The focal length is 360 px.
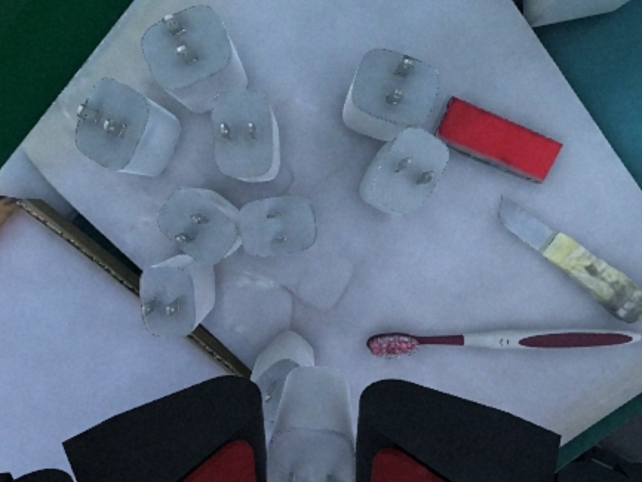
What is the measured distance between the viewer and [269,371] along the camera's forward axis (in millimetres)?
197

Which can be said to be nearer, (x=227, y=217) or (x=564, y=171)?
(x=227, y=217)

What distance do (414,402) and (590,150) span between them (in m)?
0.217

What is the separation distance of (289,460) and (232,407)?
2.8cm

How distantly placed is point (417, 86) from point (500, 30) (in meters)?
0.086

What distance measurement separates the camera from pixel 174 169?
22.9 centimetres

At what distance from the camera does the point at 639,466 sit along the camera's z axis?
0.288ft

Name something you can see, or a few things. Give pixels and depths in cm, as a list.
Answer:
- white power adapter [298,444]: 10.9 cm

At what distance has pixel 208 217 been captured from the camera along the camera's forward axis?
18.7 cm

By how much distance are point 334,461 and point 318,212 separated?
155mm

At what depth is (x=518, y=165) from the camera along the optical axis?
23.1cm

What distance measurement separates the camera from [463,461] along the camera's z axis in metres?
0.089

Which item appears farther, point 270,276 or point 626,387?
point 626,387

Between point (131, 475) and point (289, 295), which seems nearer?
point (131, 475)

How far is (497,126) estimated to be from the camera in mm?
229

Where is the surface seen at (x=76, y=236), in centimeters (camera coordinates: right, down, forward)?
(-16.2, -0.2, 22.9)

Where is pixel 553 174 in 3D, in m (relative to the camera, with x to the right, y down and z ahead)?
(0.146, -0.040, 0.239)

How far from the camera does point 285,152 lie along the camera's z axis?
23.1 centimetres
